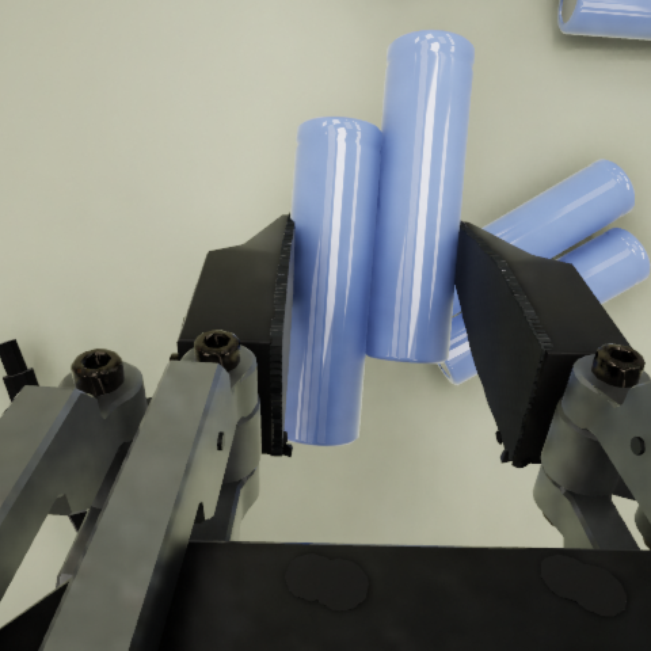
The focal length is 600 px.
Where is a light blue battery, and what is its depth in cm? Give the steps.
Position in the image: (410, 227)
Opposite edges: (405, 362), (432, 29)
Size in the image = sqrt((432 - 405)^2 + (362 - 29)^2) = 334 px
Physical size: about 6.4 cm
Depth = focal length * physical size / size in the image = 600 * 6.4 / 334 = 11.5 cm
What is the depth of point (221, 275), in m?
0.091
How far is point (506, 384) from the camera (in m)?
0.091
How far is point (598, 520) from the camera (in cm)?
7.4
